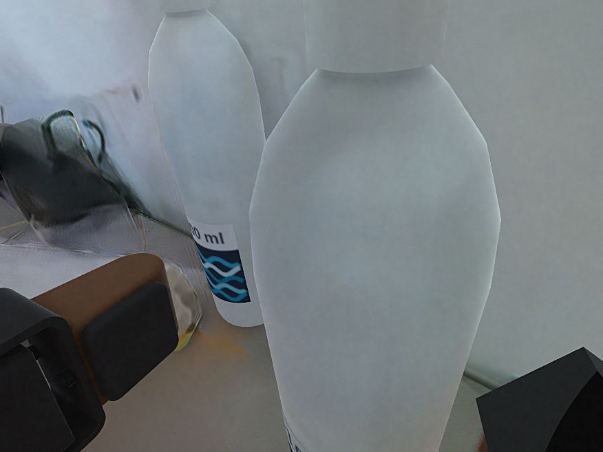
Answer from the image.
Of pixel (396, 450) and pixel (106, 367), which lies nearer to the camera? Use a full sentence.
Comparing how far pixel (396, 450) and pixel (106, 367) are from the camera, the nearer is pixel (106, 367).
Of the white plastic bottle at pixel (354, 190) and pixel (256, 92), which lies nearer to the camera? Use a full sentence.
Comparing how far the white plastic bottle at pixel (354, 190) and pixel (256, 92) are from the camera, the nearer is the white plastic bottle at pixel (354, 190).
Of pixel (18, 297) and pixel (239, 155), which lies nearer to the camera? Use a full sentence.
Comparing how far pixel (18, 297) and pixel (239, 155) are from the camera, the nearer is pixel (18, 297).
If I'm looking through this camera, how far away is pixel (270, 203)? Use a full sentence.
Looking through the camera, pixel (270, 203) is about 8.9 cm away.
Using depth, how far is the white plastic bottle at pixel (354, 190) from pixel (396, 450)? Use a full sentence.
As the crow flies, the white plastic bottle at pixel (354, 190) to pixel (396, 450) is 10.0 cm.
